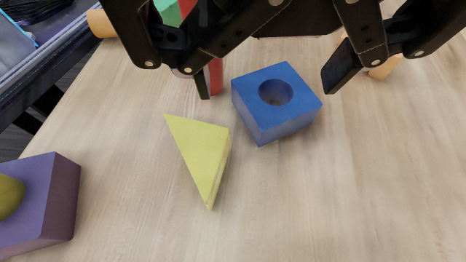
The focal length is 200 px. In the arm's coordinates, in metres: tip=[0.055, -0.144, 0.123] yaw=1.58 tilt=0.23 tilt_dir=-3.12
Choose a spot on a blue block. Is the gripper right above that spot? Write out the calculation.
Blue block: pixel (269, 124)
Where the gripper would land: (258, 121)
Error right in the picture ≈ 0.010 m
Error up in the picture ≈ -0.004 m
Picture right, in the arm's axes = (cos(yaw), sin(yaw)) = (cos(1.58), sin(1.58)) = (-0.009, 1.000)
Picture up, in the arm's axes = (-sin(yaw), cos(yaw)) = (-1.000, -0.009)
Move = error right · picture right + error up · picture up = 0.010 · (-0.009, 1.000) + (-0.004) · (-1.000, -0.009) = (0.004, 0.010) m
New position = tip + move = (0.055, -0.144) + (0.004, 0.010) = (0.059, -0.134) m
Distance to move = √(0.004² + 0.010²) = 0.011 m
Lined up (within 0.02 m)? 0.011 < 0.02, so yes
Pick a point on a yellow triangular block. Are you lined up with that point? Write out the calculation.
Yellow triangular block: pixel (200, 160)
Where the gripper would land: (258, 121)
Error right in the picture ≈ -0.057 m
Error up in the picture ≈ -0.039 m
Picture right, in the arm's axes = (cos(yaw), sin(yaw)) = (cos(1.58), sin(1.58)) = (-0.009, 1.000)
Picture up, in the arm's axes = (-sin(yaw), cos(yaw)) = (-1.000, -0.009)
Move = error right · picture right + error up · picture up = -0.057 · (-0.009, 1.000) + (-0.039) · (-1.000, -0.009) = (0.040, -0.057) m
New position = tip + move = (0.055, -0.144) + (0.040, -0.057) = (0.095, -0.201) m
Distance to move = √(0.040² + (-0.057)²) = 0.070 m
Lined up (within 0.02 m)? 0.070 ≥ 0.02, so no
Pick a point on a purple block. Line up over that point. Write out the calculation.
Purple block: pixel (47, 226)
Where the gripper would land: (258, 121)
Error right in the picture ≈ -0.179 m
Error up in the picture ≈ -0.086 m
Picture right, in the arm's axes = (cos(yaw), sin(yaw)) = (cos(1.58), sin(1.58)) = (-0.009, 1.000)
Picture up, in the arm's axes = (-sin(yaw), cos(yaw)) = (-1.000, -0.009)
Move = error right · picture right + error up · picture up = -0.179 · (-0.009, 1.000) + (-0.086) · (-1.000, -0.009) = (0.088, -0.178) m
New position = tip + move = (0.055, -0.144) + (0.088, -0.178) = (0.143, -0.322) m
Distance to move = √(0.088² + (-0.178)²) = 0.199 m
Lined up before moving (within 0.02 m)? 0.199 ≥ 0.02, so no
